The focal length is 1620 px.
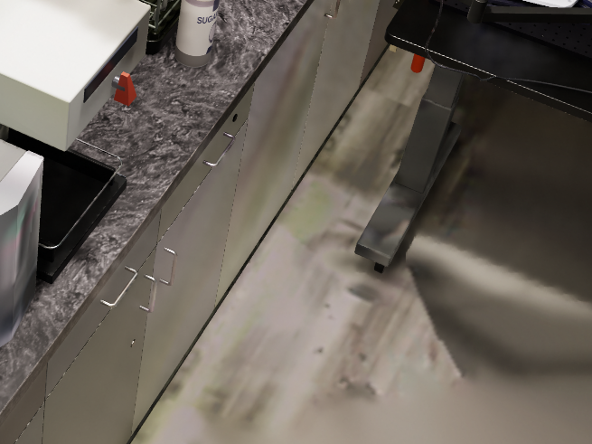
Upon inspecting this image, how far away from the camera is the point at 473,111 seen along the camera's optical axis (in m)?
4.558

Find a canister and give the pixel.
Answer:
(191, 51)

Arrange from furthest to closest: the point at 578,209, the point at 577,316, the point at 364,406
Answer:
the point at 578,209 > the point at 577,316 > the point at 364,406

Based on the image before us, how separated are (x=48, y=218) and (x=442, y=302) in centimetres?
142.5

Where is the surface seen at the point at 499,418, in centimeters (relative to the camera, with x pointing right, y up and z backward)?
(47.9, -46.2, -382.9)

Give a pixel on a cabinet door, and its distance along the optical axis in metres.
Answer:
[296,78], 3.724 metres

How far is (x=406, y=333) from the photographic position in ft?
13.000

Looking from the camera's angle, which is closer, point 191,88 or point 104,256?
point 104,256

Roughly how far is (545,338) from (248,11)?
1192mm

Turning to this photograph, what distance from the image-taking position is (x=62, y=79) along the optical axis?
253.6 cm

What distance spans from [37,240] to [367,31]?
181.2 cm

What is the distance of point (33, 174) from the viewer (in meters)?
2.537

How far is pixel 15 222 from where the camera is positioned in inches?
99.02

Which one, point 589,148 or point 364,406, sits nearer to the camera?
point 364,406

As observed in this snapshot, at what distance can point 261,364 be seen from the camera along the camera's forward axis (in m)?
3.824

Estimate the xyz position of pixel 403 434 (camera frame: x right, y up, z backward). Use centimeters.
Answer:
(24.8, -49.1, -375.2)

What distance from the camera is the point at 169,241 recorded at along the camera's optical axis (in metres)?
3.236

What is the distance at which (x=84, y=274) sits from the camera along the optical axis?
9.353 ft

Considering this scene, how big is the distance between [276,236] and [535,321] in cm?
68.4
